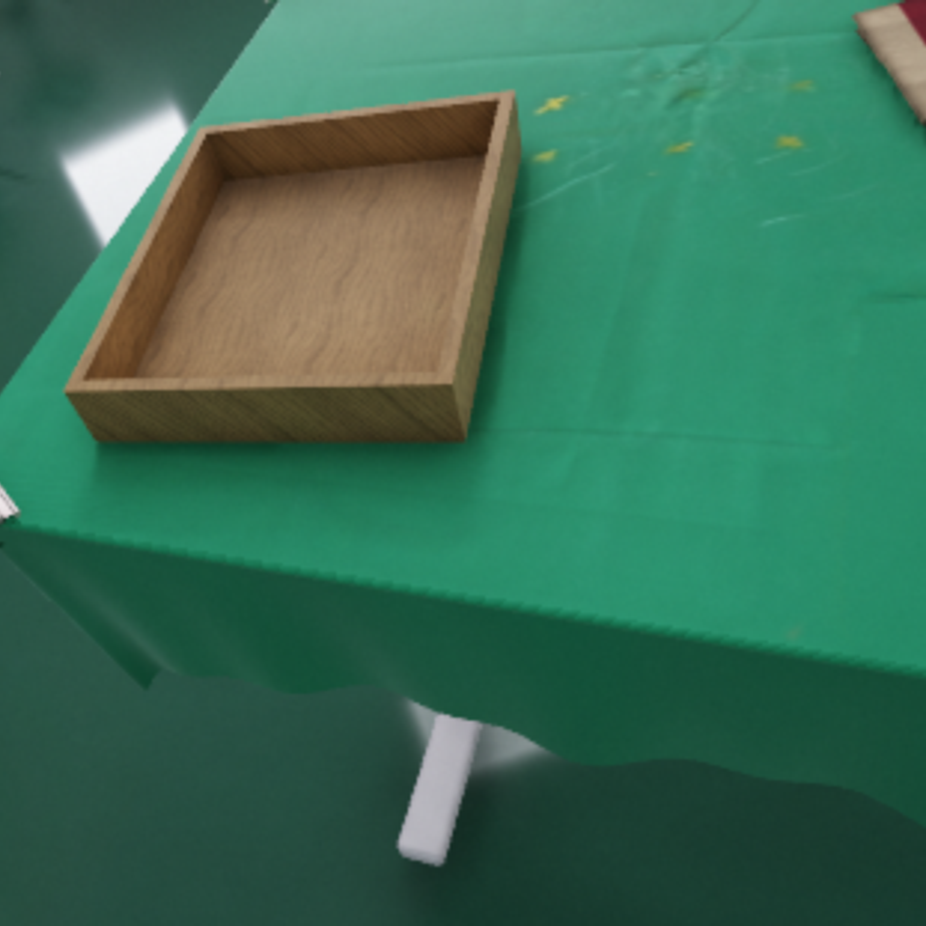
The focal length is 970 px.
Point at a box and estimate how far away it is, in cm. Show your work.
Position in the image: (308, 245)
Endpoints: (128, 266), (499, 266)
Apparent span = 499 - 128 = 371 px
Real span ~ 20.7 cm
Depth = focal length * real span / apparent span = 970 * 20.7 / 371 = 54.1 cm
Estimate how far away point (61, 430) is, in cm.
54.2
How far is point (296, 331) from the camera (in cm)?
53.4
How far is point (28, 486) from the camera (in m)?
0.52
